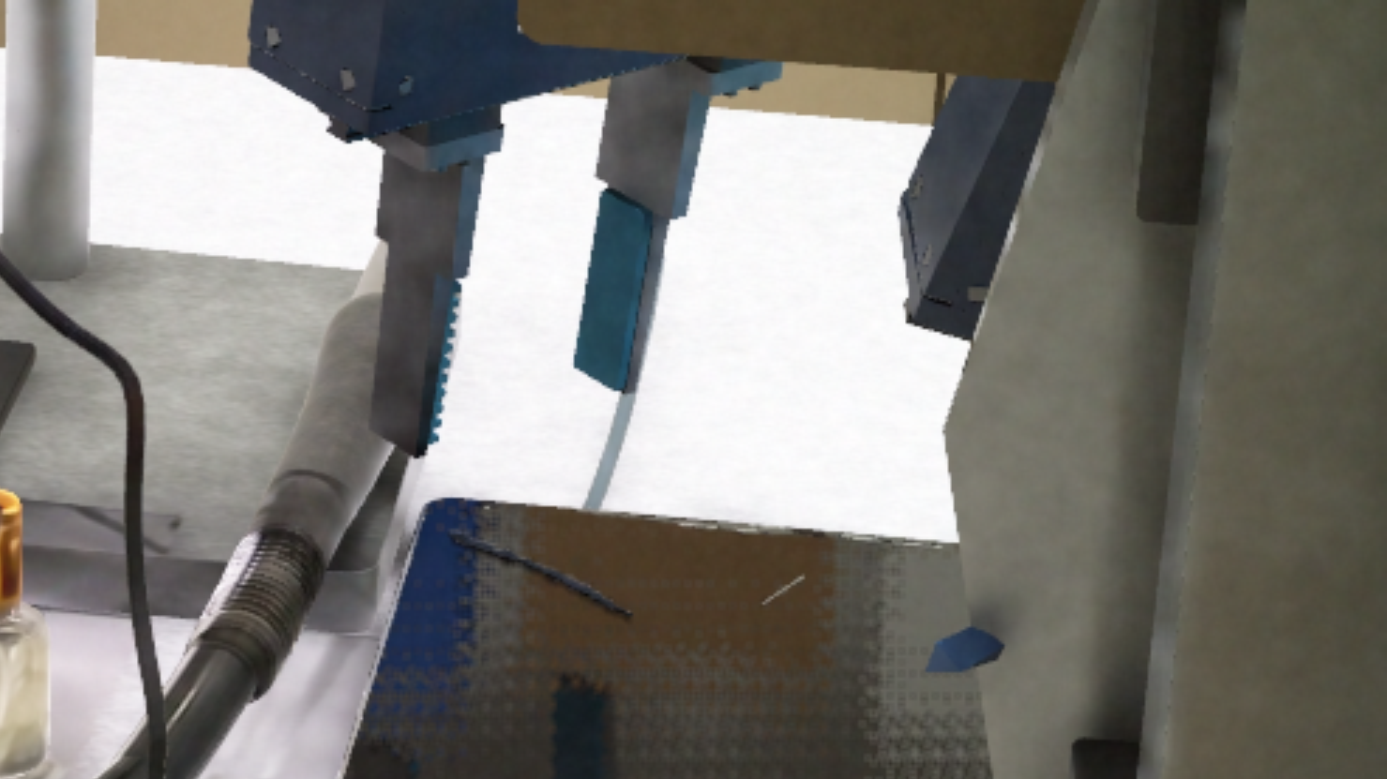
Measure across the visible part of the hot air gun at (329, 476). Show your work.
True size ≈ 2.3 cm
Edges: (281, 455), (368, 494)
Apparent size = √((368 − 281)² + (494 − 455)²) = 95 px
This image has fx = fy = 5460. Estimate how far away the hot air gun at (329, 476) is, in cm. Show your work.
Distance from the camera = focal length × true size ÷ apparent size = 5460 × 2.3 ÷ 95 = 132.2 cm
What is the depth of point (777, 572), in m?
1.34
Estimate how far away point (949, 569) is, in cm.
134.8
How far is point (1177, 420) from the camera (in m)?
0.56
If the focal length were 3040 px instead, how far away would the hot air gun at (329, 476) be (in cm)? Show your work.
Distance from the camera = focal length × true size ÷ apparent size = 3040 × 2.3 ÷ 95 = 73.6 cm
